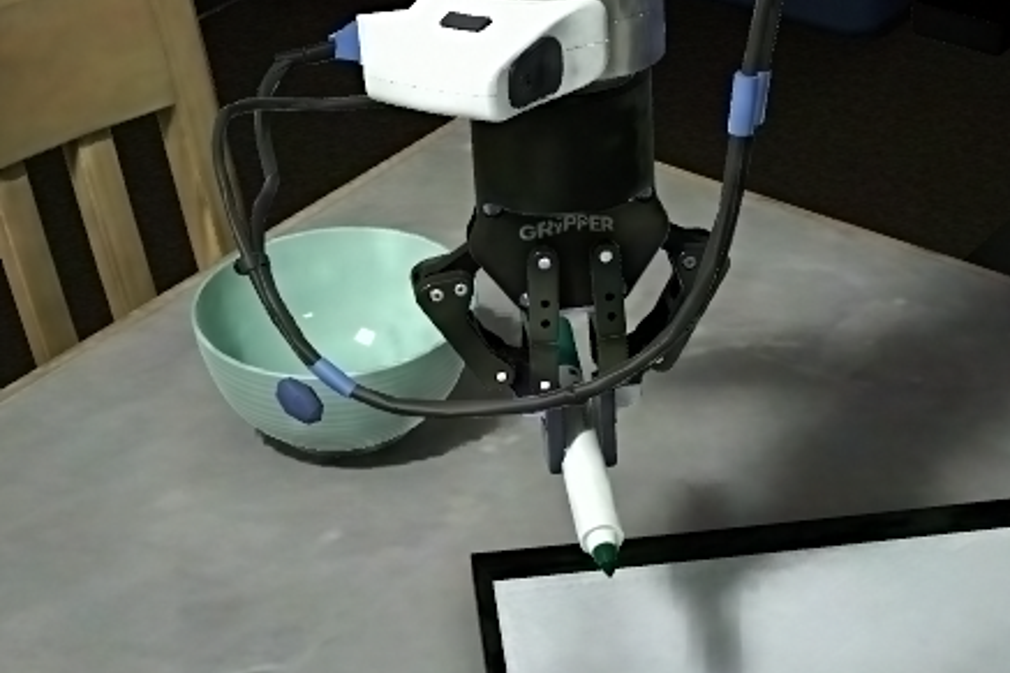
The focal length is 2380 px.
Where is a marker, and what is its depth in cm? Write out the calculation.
Location: (590, 509)
Edge pixels: (568, 496), (611, 486)
Size in the image = sqrt((611 - 568)^2 + (496 - 486)^2) = 44 px
Physical size: about 1.9 cm
Distance from the camera = focal length * physical size / size in the image = 2380 * 1.9 / 44 = 102.8 cm
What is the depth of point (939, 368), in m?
1.299
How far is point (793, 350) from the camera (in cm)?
132.0
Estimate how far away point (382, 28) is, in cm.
100.8
